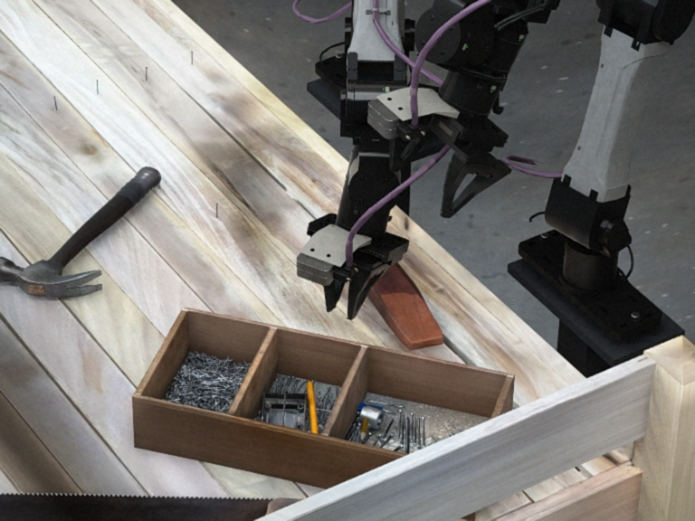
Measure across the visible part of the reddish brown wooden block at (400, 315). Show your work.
Real span ≈ 5.3 cm
Opposite edges: (387, 325), (424, 299)
Span in the image = √((424 − 387)² + (325 − 299)²) = 45 px
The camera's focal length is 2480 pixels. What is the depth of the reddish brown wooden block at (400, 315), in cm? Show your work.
Distance from the camera = focal length × real span / span in the image = 2480 × 5.3 / 45 = 292.1 cm
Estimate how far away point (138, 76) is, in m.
3.281
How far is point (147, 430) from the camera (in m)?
2.675
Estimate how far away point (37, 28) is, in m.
3.372
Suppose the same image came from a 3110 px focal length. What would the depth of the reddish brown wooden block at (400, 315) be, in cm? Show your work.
Distance from the camera = focal length × real span / span in the image = 3110 × 5.3 / 45 = 366.3 cm
